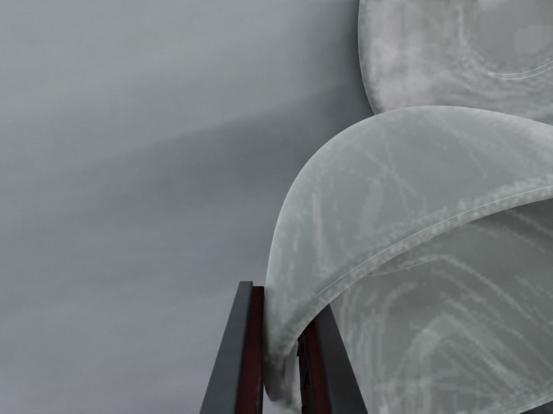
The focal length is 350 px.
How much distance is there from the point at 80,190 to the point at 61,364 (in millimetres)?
159

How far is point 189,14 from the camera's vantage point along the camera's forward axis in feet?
0.400

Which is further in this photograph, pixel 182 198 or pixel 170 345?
pixel 170 345

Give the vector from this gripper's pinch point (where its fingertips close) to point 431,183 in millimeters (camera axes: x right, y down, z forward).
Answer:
(24, -34, -38)

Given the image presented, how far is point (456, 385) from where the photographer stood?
115 mm

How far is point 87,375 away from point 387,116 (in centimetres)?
28.2

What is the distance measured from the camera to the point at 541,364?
10.5cm

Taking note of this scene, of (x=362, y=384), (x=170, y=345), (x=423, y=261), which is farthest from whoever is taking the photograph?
(x=170, y=345)

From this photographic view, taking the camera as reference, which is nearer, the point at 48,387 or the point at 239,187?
the point at 239,187

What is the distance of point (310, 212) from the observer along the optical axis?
0.073m

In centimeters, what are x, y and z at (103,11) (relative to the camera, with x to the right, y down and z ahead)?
(-5.9, -6.7, 11.8)

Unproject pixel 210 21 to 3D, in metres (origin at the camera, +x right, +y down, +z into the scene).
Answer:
(-0.024, -0.067, 0.124)

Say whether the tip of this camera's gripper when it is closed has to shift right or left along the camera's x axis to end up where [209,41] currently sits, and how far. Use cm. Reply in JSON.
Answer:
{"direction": "left", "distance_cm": 2.6}

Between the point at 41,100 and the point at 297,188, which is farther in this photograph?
the point at 41,100

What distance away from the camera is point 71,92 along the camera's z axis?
0.436 ft

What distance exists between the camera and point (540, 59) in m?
0.144

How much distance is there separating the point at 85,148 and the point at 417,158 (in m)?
0.137

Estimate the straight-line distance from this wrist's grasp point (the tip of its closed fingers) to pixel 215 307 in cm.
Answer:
14.5

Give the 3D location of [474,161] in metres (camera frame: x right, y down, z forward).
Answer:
(0.032, -0.007, 0.056)

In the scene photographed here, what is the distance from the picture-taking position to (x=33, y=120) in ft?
0.451

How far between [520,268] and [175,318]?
0.637ft

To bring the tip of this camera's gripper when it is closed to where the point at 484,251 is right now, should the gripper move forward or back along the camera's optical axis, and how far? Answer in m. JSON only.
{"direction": "forward", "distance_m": 0.031}

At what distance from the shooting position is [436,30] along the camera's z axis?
128 mm

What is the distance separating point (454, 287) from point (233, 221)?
0.106 metres

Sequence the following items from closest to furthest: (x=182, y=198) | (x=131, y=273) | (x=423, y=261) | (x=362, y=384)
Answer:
1. (x=362, y=384)
2. (x=423, y=261)
3. (x=182, y=198)
4. (x=131, y=273)

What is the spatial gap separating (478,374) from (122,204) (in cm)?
16.1

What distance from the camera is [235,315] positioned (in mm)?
76
